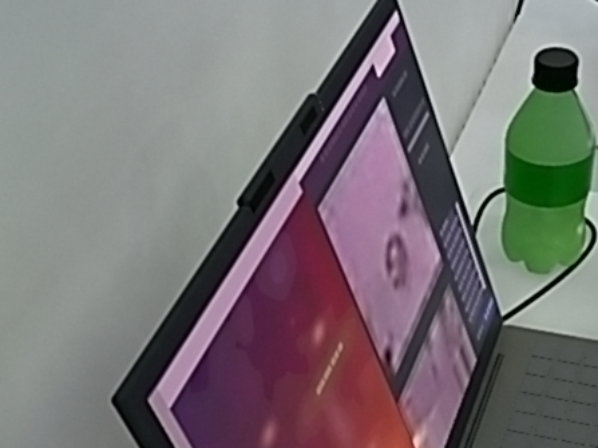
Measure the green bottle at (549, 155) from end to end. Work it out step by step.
Actual size ≈ 16.8 cm
Edge pixels: (544, 273), (555, 46)
Apparent size = sqrt((555 - 544)^2 + (273 - 46)^2) = 227 px
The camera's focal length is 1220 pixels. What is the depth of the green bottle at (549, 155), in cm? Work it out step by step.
Depth = focal length * actual size / apparent size = 1220 * 16.8 / 227 = 90.3 cm
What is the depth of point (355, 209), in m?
0.652
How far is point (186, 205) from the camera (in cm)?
75.1
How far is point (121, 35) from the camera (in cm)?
63.4
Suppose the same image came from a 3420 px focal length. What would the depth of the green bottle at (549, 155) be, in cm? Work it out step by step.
Depth = focal length * actual size / apparent size = 3420 * 16.8 / 227 = 253.1 cm
